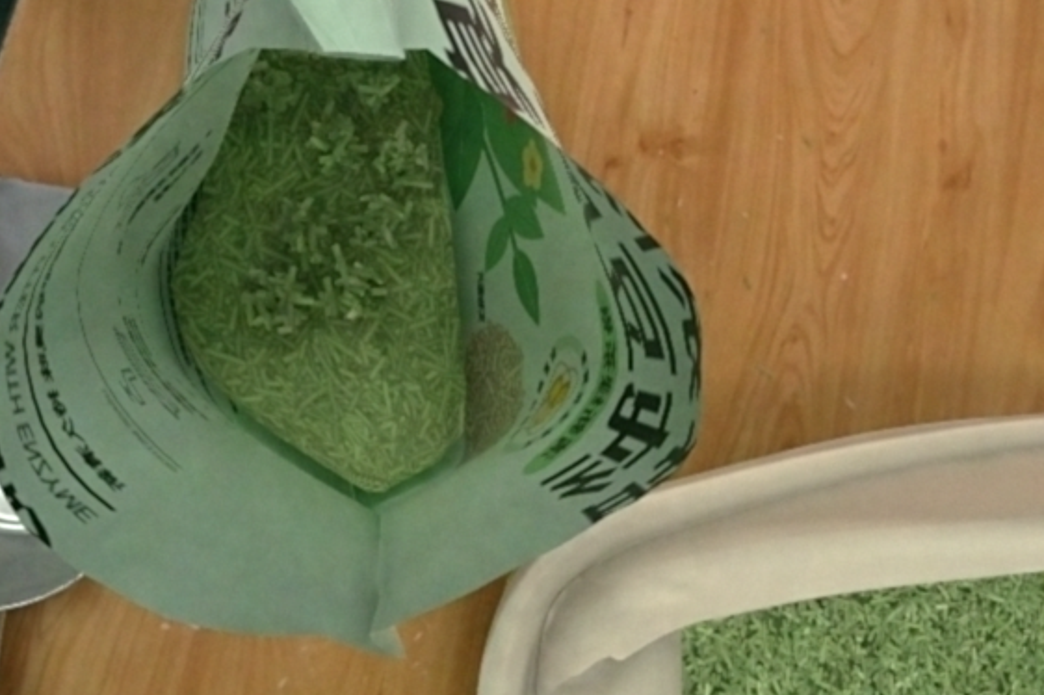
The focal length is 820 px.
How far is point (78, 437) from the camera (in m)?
0.14
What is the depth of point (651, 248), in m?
0.13
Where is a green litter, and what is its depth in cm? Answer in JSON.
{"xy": [287, 287], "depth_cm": 23.4}
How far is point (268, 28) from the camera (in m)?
0.11
